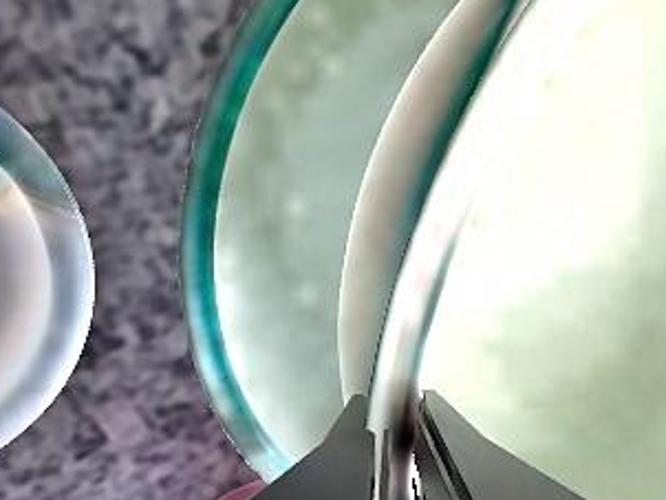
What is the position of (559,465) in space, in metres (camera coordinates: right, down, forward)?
(0.073, 0.070, 0.274)

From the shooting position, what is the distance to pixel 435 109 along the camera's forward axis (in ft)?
0.508

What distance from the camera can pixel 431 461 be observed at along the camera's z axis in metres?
0.125

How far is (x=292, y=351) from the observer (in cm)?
33.6

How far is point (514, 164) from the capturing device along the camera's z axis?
23.0 centimetres

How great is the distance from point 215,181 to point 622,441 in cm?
15.9

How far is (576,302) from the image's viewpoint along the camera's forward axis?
0.258 m

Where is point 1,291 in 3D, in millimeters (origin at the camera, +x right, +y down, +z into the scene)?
(-114, 15, 306)

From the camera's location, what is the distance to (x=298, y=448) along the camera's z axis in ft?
0.989

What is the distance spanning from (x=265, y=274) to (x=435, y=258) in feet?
0.656

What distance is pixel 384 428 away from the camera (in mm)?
140

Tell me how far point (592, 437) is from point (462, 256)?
0.301 ft

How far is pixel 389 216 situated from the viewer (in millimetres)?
158

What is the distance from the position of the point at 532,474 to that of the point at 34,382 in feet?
0.720

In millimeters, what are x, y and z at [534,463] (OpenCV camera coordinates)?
(64, 68, 270)

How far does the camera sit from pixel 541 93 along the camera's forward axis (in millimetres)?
226
